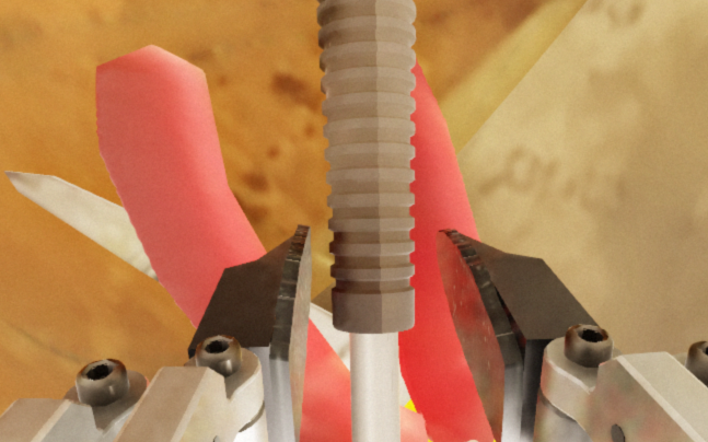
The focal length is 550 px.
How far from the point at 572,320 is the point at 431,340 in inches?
2.82

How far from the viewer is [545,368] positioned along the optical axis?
6.9 cm

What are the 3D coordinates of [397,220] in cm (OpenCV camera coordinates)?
(1.0, 0.0, 12.5)

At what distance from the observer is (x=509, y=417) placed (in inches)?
3.12

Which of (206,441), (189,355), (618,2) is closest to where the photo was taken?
(206,441)

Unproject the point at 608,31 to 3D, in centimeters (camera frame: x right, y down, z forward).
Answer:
(7.3, -5.4, 16.0)

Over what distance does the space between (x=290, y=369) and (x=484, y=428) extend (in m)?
0.09

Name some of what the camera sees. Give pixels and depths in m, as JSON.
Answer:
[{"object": "yellow handled scissors", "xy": [82, 207], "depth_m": 0.151}, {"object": "red handled pliers", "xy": [200, 232], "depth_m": 0.131}]

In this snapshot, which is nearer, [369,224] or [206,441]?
[206,441]

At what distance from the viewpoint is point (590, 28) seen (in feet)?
0.52

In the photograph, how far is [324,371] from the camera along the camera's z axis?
139 millimetres

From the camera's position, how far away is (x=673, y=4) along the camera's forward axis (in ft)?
0.53

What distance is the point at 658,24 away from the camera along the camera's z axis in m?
0.16

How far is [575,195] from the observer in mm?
162

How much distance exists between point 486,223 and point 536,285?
72 millimetres

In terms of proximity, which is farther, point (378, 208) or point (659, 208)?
point (659, 208)

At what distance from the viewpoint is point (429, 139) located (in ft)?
0.49

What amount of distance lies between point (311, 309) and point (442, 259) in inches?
1.90
